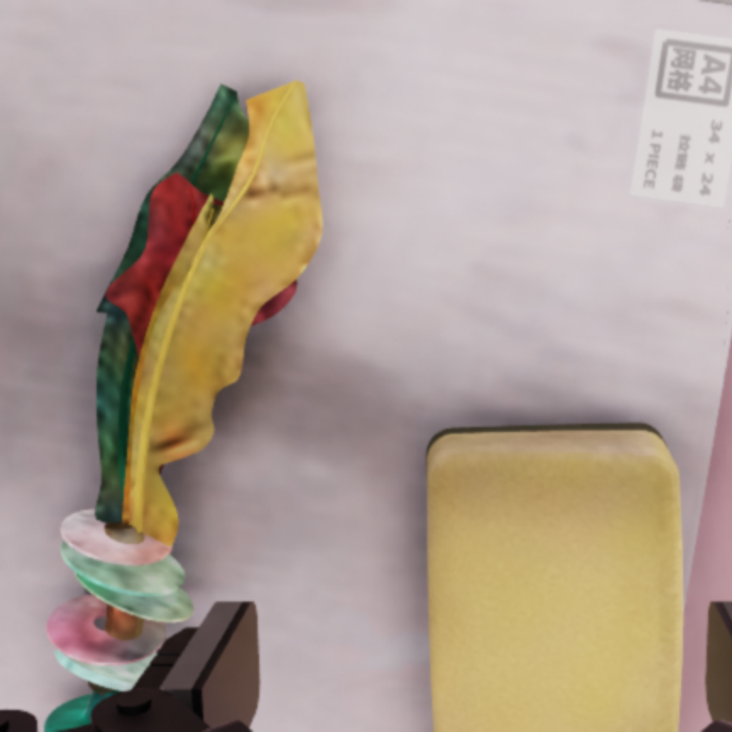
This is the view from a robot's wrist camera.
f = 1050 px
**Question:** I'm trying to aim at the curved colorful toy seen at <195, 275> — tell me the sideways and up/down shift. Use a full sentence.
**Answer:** Getting the TCP in line with the curved colorful toy seen at <195, 275> takes 7.6 cm to the left and 6.2 cm up.

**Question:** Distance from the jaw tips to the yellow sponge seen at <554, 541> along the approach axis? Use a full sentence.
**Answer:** The approach-axis offset between the TCP and the yellow sponge seen at <554, 541> is 8.2 cm.

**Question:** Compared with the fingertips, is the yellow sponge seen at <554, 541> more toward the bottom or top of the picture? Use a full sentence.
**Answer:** The yellow sponge seen at <554, 541> is closer to the top edge than the fingertips.

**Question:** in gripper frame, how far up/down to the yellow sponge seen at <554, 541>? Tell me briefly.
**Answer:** Move 1.0 cm down.

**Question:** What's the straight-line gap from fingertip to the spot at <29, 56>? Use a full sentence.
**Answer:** Measured at the fingertips, my distance to the spot at <29, 56> is 20.9 cm.

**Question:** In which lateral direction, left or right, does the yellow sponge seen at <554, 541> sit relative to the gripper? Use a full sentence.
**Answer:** Aligning the TCP with the yellow sponge seen at <554, 541> requires a shift to the right.

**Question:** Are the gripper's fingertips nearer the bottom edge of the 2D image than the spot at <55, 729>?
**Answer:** No.

